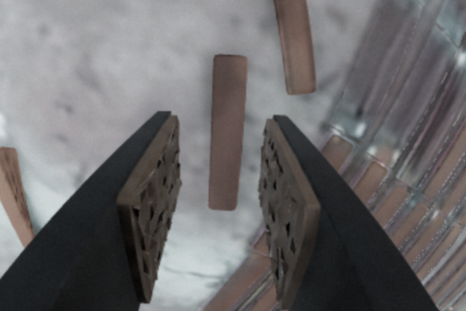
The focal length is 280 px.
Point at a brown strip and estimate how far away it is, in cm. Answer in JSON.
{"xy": [221, 157], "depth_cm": 11.1}
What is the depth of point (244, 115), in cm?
10.4
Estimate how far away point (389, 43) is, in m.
0.09
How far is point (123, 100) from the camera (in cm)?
10.4
